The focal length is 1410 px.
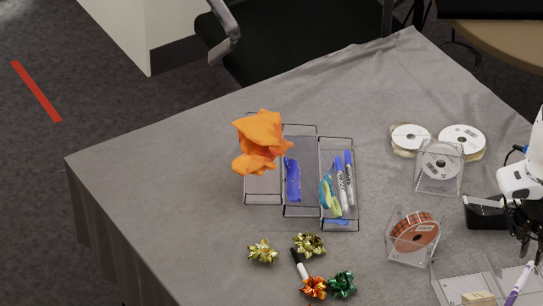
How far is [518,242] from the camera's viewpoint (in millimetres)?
2611

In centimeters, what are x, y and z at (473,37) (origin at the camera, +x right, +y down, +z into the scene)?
(48.3, -27.5, 335.9)

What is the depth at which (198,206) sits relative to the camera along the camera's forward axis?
9.344ft

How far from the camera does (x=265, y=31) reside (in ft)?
12.348

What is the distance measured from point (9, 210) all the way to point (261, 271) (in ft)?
4.506

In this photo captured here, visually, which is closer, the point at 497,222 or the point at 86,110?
the point at 497,222

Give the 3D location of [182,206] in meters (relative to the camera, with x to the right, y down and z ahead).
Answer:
(-0.180, 0.109, 2.847)

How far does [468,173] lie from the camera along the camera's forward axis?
293.7 centimetres

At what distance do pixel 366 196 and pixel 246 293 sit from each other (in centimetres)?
36.8

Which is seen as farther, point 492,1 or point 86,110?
point 86,110

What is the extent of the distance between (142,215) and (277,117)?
34.1 centimetres

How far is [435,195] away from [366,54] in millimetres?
495

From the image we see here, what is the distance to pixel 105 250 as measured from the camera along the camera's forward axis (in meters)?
2.955

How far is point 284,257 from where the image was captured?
2740mm

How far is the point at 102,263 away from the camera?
299.3 centimetres

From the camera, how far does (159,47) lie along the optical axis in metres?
4.304

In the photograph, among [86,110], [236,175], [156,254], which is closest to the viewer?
[156,254]
